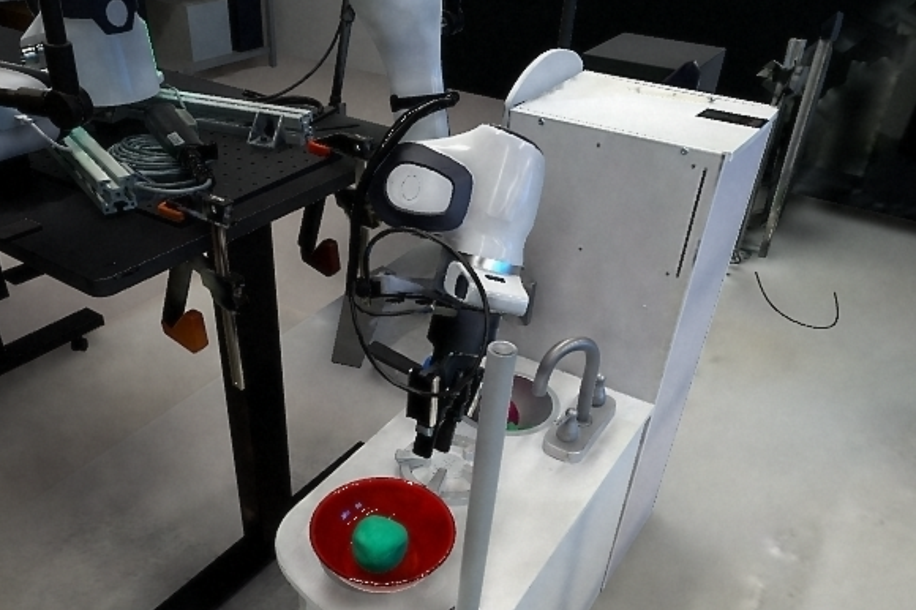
How wide must the gripper open to fit around the green plushie @ 387,536?
[A] 1.2 inches
[B] 2.4 inches
B
Is the toy tap spout or the green plushie @ 387,536 the nearer one?
[A] the toy tap spout
[B] the green plushie
B
